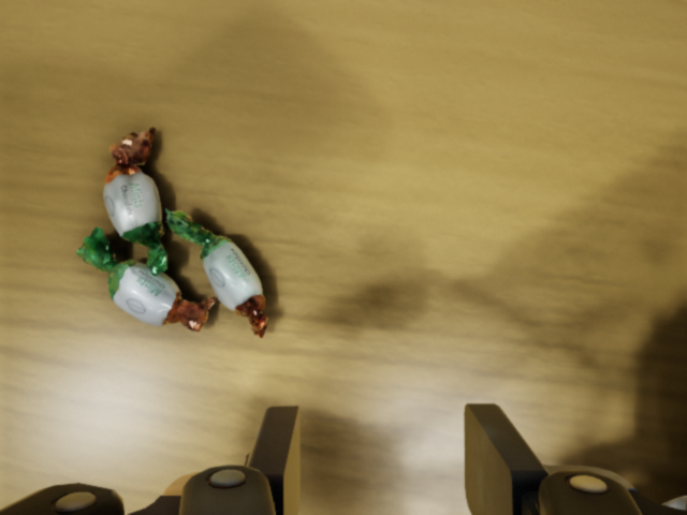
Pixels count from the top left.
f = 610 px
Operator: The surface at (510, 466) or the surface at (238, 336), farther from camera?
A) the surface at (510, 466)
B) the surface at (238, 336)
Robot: B)
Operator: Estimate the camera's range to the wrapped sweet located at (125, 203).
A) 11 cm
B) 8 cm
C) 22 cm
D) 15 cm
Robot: C)
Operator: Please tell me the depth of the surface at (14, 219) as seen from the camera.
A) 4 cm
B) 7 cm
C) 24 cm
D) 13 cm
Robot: C)
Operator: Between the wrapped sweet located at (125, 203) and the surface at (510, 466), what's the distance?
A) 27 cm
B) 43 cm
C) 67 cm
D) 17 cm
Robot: D)
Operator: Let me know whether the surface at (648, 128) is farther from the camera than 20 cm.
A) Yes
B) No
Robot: A)
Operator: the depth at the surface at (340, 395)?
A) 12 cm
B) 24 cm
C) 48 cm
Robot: B)
